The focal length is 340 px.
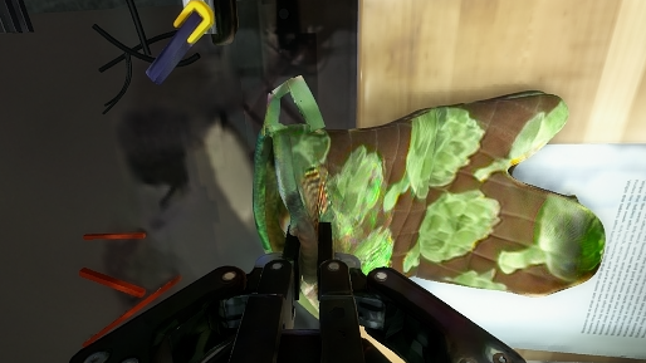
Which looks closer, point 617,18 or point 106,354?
point 106,354

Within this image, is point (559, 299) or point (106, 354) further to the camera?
point (559, 299)

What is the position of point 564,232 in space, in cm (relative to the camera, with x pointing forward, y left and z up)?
(27.2, -19.4, -4.2)

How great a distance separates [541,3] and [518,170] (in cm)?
12.4

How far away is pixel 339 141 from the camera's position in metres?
0.20

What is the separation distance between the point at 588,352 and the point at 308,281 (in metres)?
0.35

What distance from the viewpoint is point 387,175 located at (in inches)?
9.07

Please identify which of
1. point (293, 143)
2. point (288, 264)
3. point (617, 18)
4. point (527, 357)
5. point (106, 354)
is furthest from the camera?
point (527, 357)

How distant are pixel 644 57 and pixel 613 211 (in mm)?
121

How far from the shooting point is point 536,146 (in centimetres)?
25.6

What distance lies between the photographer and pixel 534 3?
0.25 metres

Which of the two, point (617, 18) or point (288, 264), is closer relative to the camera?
point (288, 264)

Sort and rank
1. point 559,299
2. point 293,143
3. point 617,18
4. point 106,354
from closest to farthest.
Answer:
point 106,354 < point 293,143 < point 617,18 < point 559,299

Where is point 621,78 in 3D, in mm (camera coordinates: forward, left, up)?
(253, -219, 75)

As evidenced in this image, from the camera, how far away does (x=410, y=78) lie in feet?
0.92

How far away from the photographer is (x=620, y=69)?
0.25 metres

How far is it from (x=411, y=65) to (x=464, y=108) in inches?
2.16

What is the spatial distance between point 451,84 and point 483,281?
168 millimetres

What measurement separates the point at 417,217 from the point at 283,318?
0.20m

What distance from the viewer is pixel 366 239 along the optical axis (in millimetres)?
238

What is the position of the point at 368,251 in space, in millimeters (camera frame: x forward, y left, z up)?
(256, -35, -54)

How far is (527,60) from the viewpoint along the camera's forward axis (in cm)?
26.0

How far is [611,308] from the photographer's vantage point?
0.32 m
